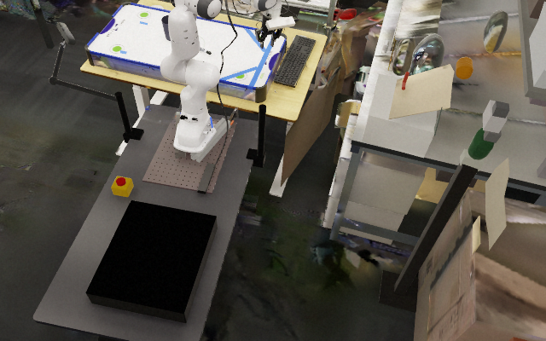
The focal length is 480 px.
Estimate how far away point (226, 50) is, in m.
2.645
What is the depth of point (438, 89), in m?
1.988
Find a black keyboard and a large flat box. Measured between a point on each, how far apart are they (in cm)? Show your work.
Black keyboard: pixel (292, 67), depth ≈ 266.7 cm
Large flat box: pixel (152, 282), depth ≈ 172.7 cm
Offset across the image ≈ 111.7 cm
Depth offset = 266.7 − 172.7 = 94.0 cm
Total distance = √(offset across the image² + depth offset²) = √(111.7² + 94.0²) = 146.0 cm
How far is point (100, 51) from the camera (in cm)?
259.1
